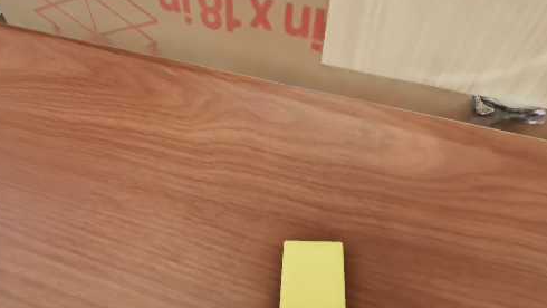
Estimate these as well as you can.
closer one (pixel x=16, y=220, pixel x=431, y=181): pixel x=431, y=181
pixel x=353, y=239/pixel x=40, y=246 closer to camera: pixel x=353, y=239
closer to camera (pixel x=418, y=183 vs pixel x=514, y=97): pixel x=418, y=183
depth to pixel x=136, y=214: 15.9 centimeters
